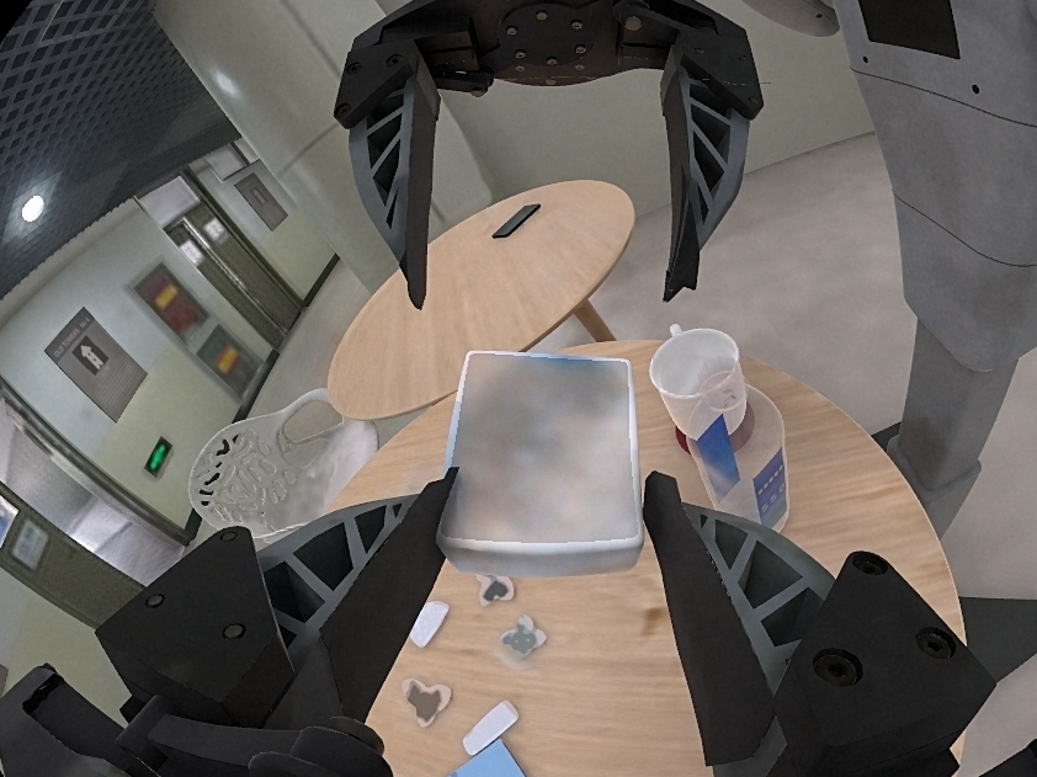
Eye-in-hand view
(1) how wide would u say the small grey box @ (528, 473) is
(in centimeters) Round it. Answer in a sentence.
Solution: I'd put it at 5 cm.
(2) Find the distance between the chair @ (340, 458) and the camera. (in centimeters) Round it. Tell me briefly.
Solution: Looks like 156 cm.
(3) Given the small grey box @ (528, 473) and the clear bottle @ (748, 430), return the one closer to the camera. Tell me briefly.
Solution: The small grey box, it seems.
